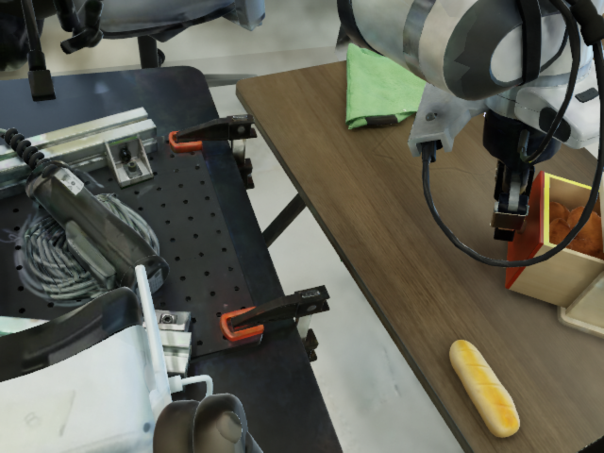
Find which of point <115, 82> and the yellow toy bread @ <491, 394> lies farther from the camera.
point <115, 82>
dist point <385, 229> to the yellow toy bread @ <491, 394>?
22.8cm
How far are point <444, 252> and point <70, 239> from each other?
41.8cm
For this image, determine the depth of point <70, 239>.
54.2cm
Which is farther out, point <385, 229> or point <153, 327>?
point <385, 229>
